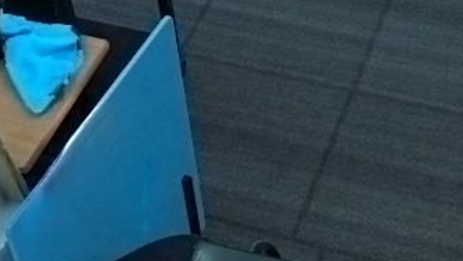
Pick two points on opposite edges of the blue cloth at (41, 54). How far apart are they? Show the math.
True span ~ 14.8 cm
Edge pixels: (5, 64), (80, 45)
Span in pixels = sqrt((80 - 5)**2 + (64 - 45)**2) = 77 px
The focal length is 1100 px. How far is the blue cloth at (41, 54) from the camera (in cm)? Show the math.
Depth = focal length * true span / span in pixels = 1100 * 14.8 / 77 = 211.4 cm
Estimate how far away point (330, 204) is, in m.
2.667
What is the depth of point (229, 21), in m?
3.171
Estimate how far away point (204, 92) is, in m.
2.976
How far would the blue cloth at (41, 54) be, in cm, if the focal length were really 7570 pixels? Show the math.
Depth = focal length * true span / span in pixels = 7570 * 14.8 / 77 = 1455.0 cm
